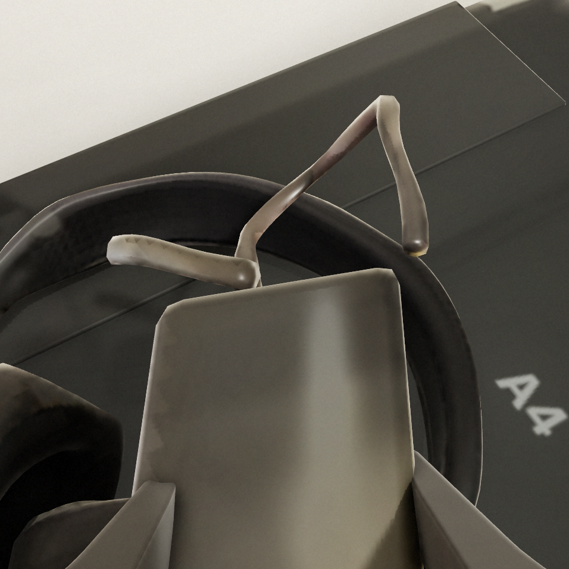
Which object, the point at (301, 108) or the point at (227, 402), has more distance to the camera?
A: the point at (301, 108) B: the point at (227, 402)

A: the point at (301, 108)

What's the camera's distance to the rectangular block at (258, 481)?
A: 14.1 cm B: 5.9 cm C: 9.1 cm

C: 9.1 cm

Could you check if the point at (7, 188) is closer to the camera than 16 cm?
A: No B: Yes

A: No

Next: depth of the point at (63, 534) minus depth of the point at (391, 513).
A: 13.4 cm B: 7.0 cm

B: 7.0 cm

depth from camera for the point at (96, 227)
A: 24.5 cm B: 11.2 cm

A: 24.5 cm

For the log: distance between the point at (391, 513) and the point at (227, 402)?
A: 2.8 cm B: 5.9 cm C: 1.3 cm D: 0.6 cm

A: 2.8 cm

